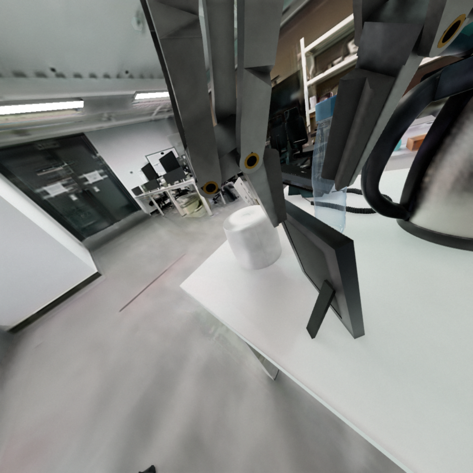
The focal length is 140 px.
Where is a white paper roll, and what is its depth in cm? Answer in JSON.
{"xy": [251, 250], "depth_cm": 27.1}
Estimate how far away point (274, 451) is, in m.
0.56
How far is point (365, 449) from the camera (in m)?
0.50
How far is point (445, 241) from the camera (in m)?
0.20
